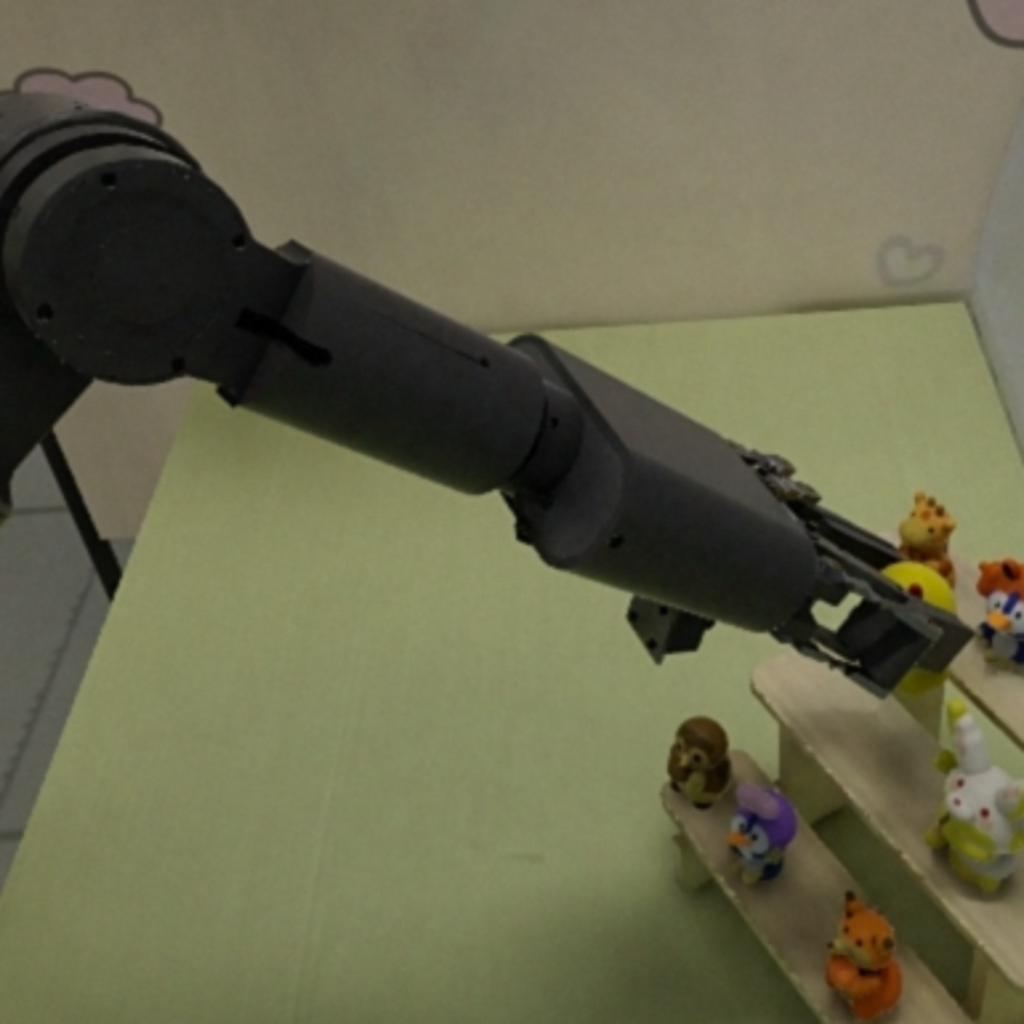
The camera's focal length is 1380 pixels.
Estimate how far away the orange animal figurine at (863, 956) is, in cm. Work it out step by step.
Real size ≈ 5.1 cm
Endpoints: (863, 904), (863, 1020)
Apparent size = 1020 - 904 = 116 px
Depth = focal length × real size / apparent size = 1380 × 5.1 / 116 = 60.7 cm
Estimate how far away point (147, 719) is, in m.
0.806
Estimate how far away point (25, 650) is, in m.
1.884
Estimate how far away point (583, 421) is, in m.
0.424
